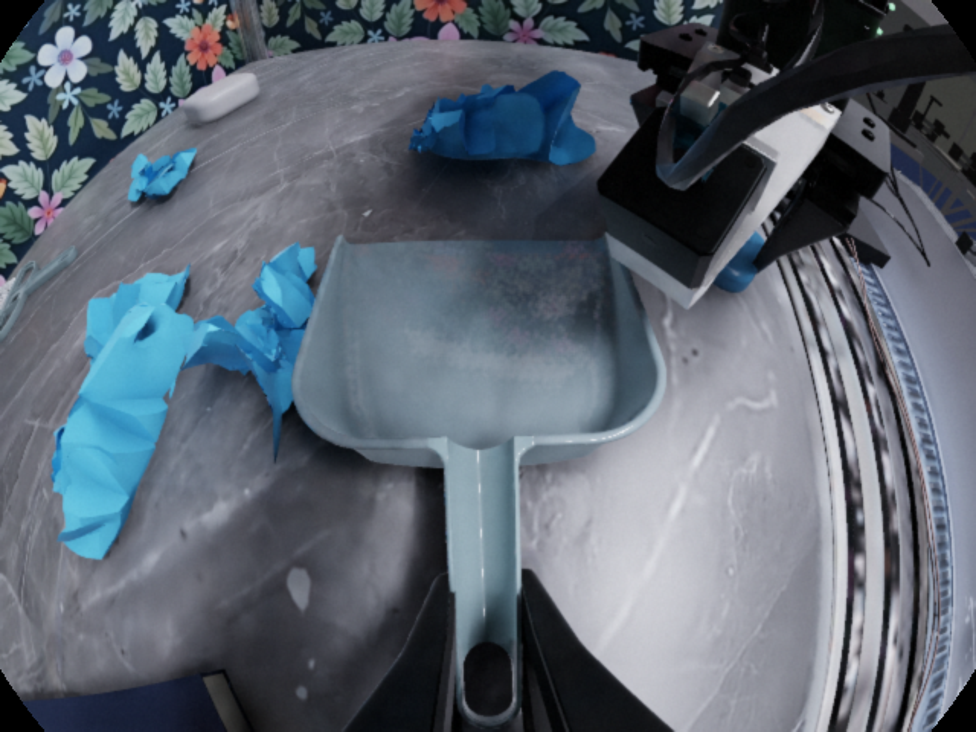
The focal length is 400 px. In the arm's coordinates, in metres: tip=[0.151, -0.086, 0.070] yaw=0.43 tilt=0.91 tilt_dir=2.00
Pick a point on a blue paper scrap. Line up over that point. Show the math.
Blue paper scrap: at (109, 420)
Where the gripper would land: (484, 591)
Gap right in the picture ≈ -0.150 m
Gap up in the picture ≈ 0.049 m
Picture right, in the arm's axes = (cos(yaw), sin(yaw)) = (cos(0.43), sin(0.43)) = (0.909, 0.417)
Picture up, in the arm's axes = (-sin(yaw), cos(yaw)) = (-0.417, 0.909)
Move = gap right * picture right + gap up * picture up = -0.150 * (0.909, 0.417) + 0.049 * (-0.417, 0.909) = (-0.157, -0.018) m
Target = tip + move = (0.151, -0.086) + (-0.157, -0.018) = (-0.006, -0.104) m
Distance to move = sqrt((-0.157)^2 + (-0.018)^2) = 0.158 m
Lined up before the move (within 0.02 m)? 0.158 >= 0.02, so no
